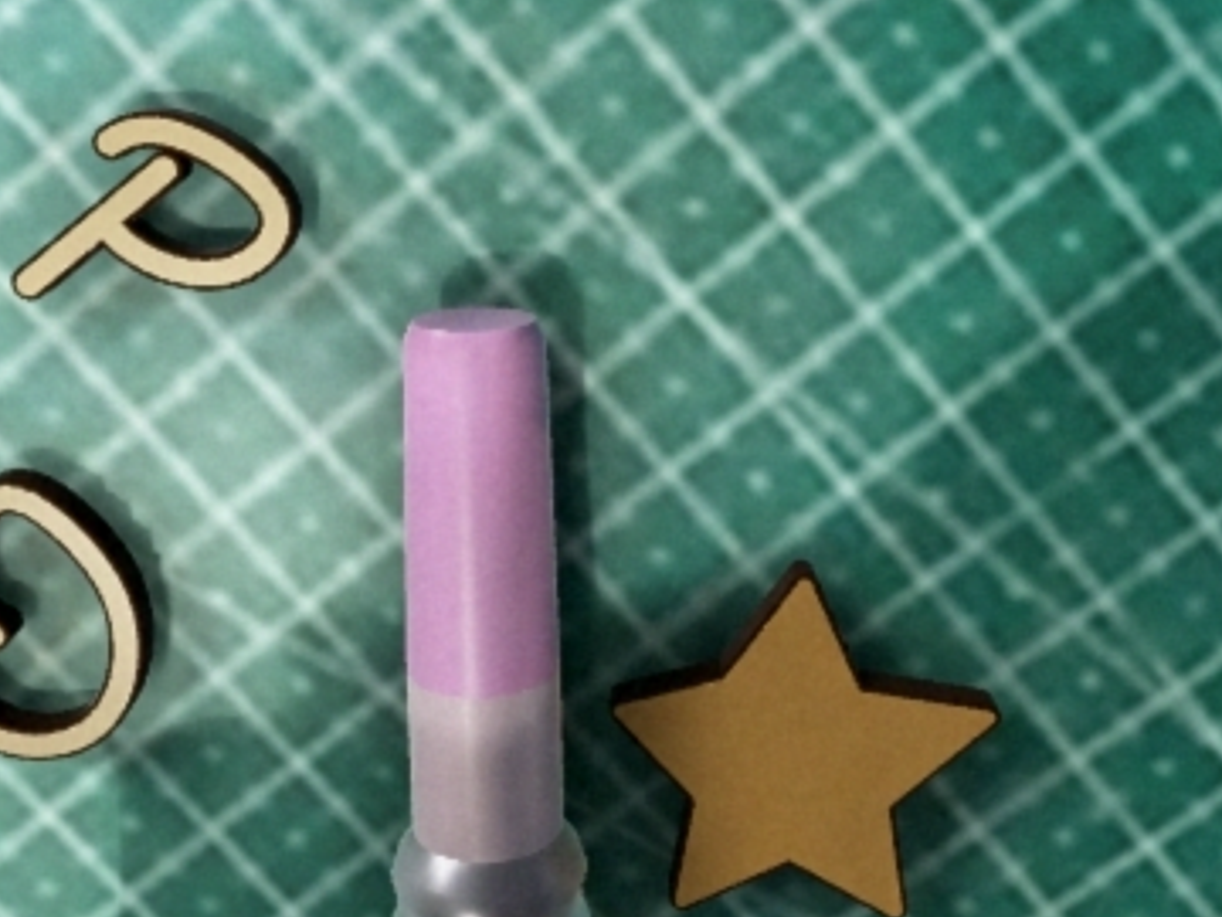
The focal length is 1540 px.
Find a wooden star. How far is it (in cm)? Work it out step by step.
Location: (779, 701)
Edge pixels: (654, 672), (899, 848)
Size in pixels = √((899 - 654)² + (848 - 672)²) = 302 px
Physical size ≈ 2.4 cm
Depth = focal length · physical size / size in pixels = 1540 · 2.4 / 302 = 12.2 cm
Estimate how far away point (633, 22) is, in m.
0.116
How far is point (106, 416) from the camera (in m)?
0.124
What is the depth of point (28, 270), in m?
0.117
